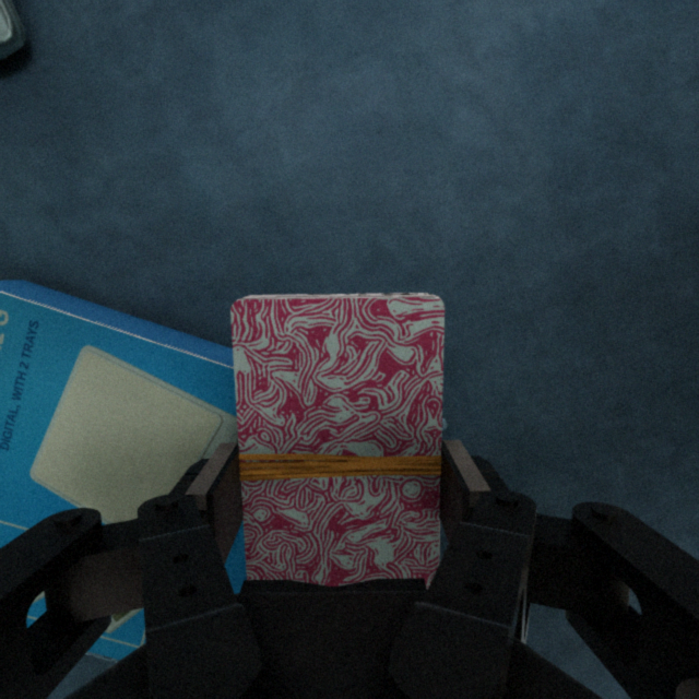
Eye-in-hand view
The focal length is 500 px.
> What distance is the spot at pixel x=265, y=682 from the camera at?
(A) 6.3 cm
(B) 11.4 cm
(A)
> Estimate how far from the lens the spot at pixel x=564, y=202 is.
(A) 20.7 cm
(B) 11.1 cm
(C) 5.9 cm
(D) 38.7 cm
(A)
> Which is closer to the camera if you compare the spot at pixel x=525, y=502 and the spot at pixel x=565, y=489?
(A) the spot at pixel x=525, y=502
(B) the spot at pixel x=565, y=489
(A)
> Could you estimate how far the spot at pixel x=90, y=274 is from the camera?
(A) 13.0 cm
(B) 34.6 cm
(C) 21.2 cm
(C)
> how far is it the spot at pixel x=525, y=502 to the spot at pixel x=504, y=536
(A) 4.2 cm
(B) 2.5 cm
(B)
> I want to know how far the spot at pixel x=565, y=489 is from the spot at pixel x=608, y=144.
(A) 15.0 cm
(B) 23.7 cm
(A)
